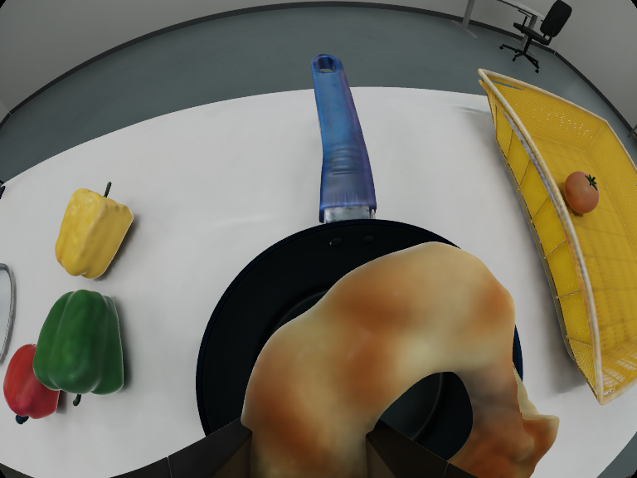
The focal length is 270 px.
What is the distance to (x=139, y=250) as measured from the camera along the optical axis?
233 mm

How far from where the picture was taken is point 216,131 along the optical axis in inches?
12.29

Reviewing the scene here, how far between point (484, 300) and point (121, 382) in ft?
0.815

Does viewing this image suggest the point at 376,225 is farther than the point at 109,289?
No

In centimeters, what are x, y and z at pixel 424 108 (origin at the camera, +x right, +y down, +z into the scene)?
(15.2, -18.8, 33.9)

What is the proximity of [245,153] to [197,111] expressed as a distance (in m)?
0.135

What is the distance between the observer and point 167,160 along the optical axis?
0.291 metres

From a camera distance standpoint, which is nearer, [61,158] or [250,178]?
[250,178]

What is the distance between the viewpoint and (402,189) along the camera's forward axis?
26.7 centimetres

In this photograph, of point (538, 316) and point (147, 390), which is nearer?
point (147, 390)

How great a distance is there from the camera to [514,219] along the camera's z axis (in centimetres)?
25.2

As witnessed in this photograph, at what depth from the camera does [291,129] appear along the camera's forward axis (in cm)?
30.9

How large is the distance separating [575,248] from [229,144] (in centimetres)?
37.3

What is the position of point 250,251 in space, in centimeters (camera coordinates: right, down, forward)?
(-6.0, 1.1, 23.4)

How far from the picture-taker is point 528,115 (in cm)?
29.5

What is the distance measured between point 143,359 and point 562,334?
402mm

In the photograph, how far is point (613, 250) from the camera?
0.219 m

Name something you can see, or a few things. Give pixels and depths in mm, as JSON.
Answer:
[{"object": "yellow bell pepper", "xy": [110, 221], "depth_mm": 203}, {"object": "green bell pepper", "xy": [82, 356], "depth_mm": 127}, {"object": "donut", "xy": [461, 324], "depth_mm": 53}]
